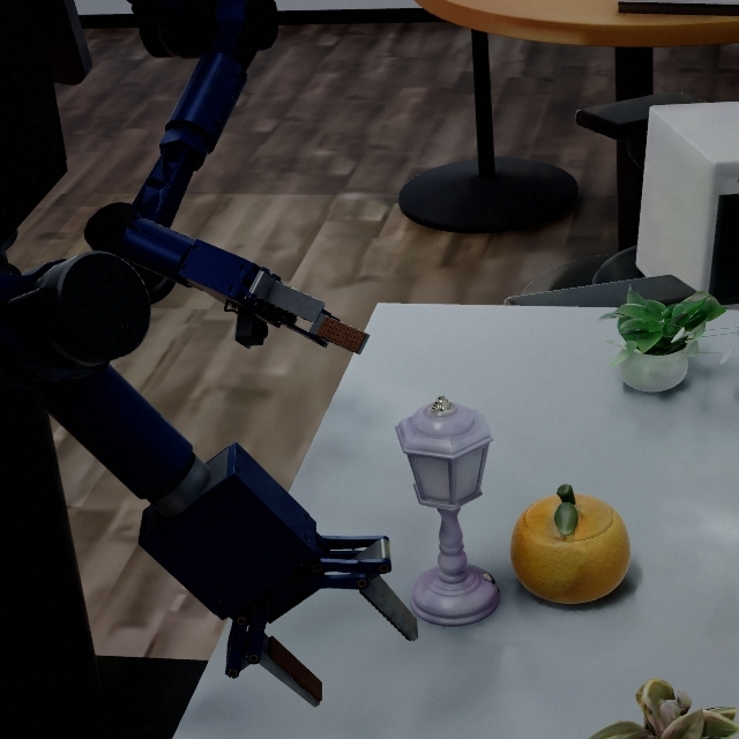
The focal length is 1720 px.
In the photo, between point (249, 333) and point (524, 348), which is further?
point (524, 348)

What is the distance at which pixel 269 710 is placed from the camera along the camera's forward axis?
1.335 m

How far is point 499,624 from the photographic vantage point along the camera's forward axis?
1.410 metres

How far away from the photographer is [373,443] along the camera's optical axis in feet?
5.531

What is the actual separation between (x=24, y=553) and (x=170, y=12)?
69.1cm

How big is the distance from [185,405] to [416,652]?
204.1 centimetres

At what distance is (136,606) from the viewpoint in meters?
2.788

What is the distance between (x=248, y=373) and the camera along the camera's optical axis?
3.479 metres

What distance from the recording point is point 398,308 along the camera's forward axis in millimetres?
1950

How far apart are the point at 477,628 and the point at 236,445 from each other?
387 mm

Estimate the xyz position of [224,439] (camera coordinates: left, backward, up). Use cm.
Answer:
(27.4, -324.9, -13.2)

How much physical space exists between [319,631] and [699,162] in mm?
1192

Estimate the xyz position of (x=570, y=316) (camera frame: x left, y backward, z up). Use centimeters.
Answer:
(-22.2, -189.6, 5.8)

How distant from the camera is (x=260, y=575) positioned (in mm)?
1108

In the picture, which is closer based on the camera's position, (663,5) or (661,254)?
(661,254)

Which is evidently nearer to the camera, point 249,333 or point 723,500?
point 723,500

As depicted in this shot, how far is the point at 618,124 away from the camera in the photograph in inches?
104.86
